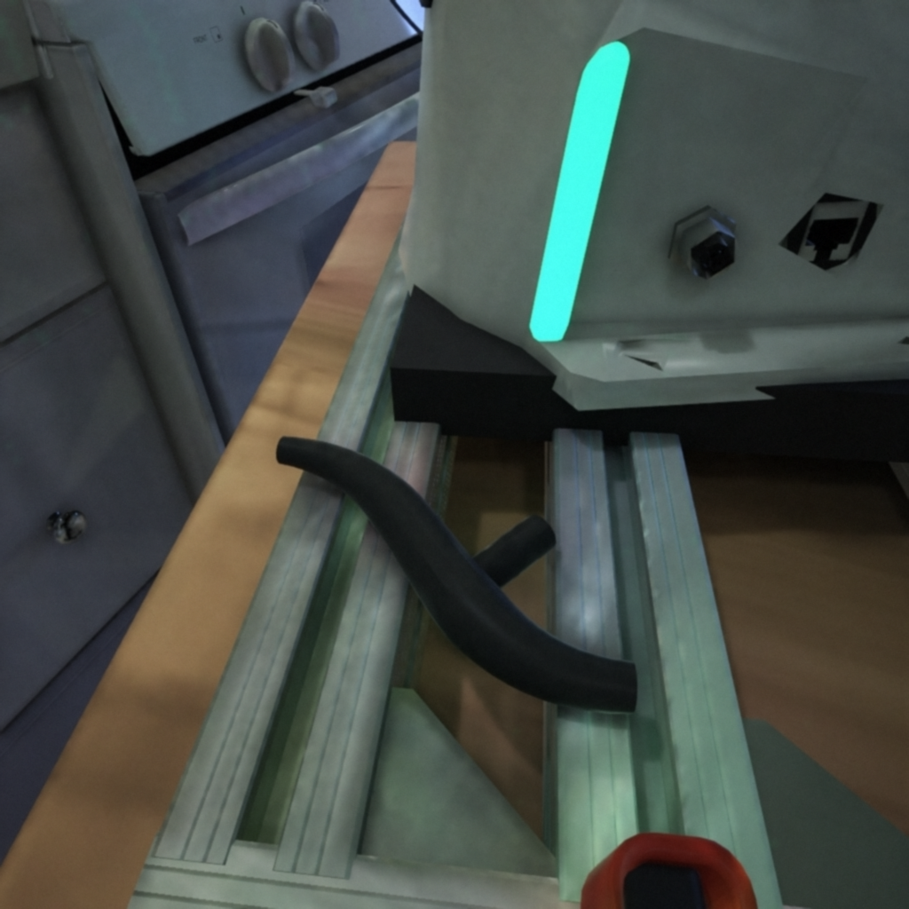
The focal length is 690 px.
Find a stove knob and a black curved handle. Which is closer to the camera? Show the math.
Stove knob: at (319, 48), depth ≈ 64.2 cm
Black curved handle: at (467, 593), depth ≈ 14.7 cm
Comparison: 14.7 < 64.2
Closer to the camera: black curved handle
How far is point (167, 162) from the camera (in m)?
0.60
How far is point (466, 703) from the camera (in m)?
0.18
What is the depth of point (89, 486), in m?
0.63
